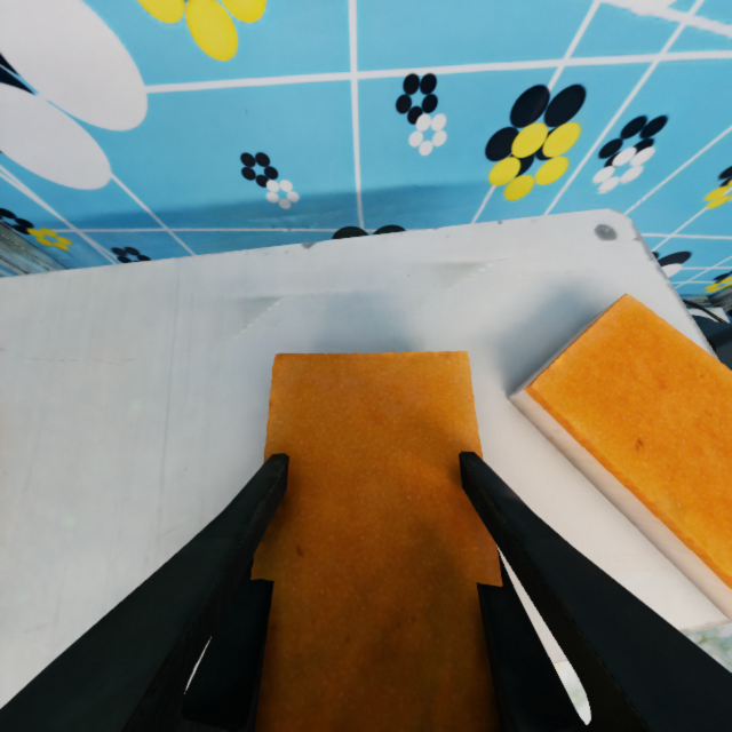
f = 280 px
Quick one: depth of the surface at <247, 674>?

About 2.6 inches

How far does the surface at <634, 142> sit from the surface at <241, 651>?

About 19.8 inches

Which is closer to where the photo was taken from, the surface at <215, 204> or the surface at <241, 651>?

The surface at <241, 651>

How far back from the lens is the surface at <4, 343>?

About 5.3 inches

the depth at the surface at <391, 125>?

About 10.6 inches

